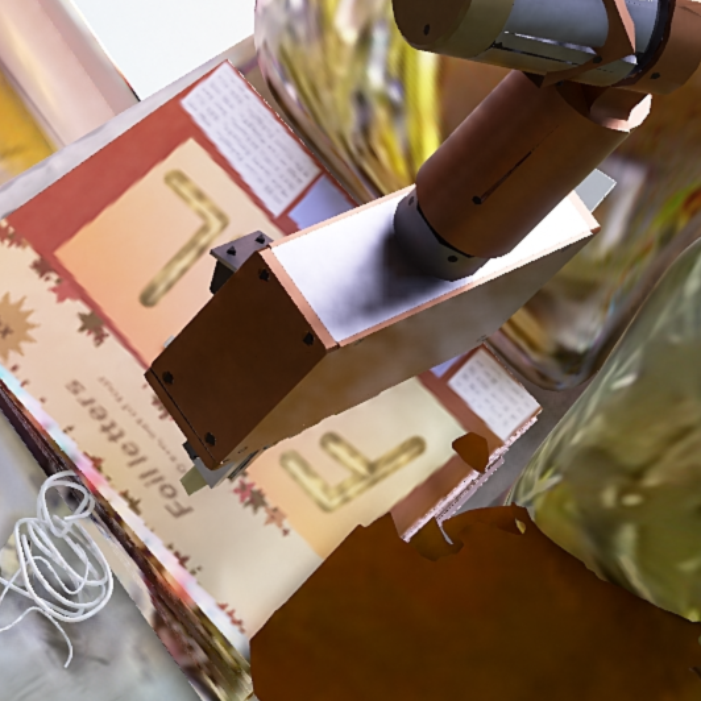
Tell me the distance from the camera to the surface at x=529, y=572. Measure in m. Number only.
1.35
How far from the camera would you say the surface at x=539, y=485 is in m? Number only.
1.36
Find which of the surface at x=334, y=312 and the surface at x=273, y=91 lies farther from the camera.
surface at x=273, y=91
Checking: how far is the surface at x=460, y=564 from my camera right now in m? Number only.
1.36
